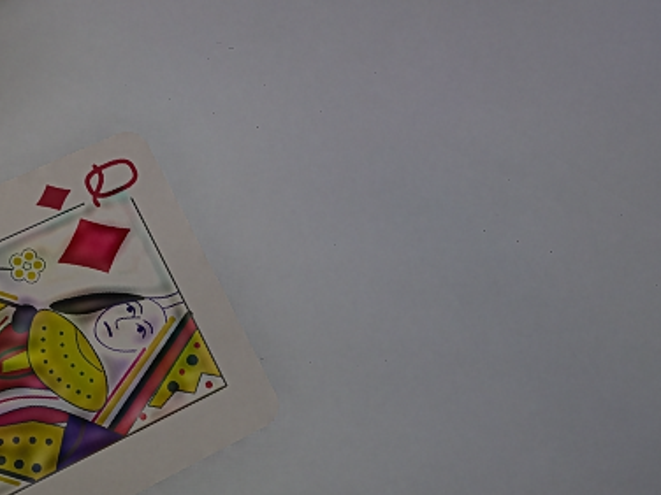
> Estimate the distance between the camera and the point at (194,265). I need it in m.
roughly 0.191 meters
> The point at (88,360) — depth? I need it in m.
roughly 0.183 meters
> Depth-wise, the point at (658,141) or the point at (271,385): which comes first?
the point at (271,385)
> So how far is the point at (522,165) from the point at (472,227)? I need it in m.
roughly 0.016 meters
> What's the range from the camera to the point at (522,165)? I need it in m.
roughly 0.214 meters
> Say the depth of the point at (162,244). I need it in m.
roughly 0.191 meters
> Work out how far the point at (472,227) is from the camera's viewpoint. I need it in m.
roughly 0.208 meters
